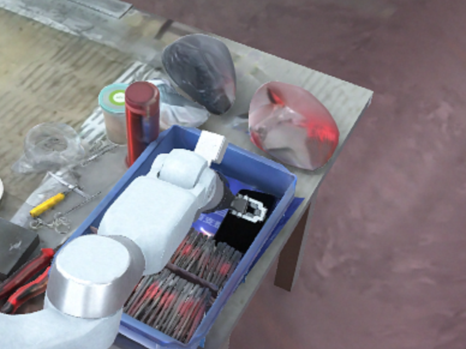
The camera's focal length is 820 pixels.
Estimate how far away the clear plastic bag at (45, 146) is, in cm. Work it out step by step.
Actual size ≈ 9.3 cm
Edge pixels: (43, 122), (48, 169)
Size in the image = √((48 − 43)² + (169 − 122)²) = 47 px
Depth = focal length × actual size ÷ size in the image = 820 × 9.3 ÷ 47 = 162.3 cm
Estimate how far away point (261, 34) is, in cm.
287.3
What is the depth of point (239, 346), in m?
2.12
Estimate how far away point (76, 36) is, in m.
1.87
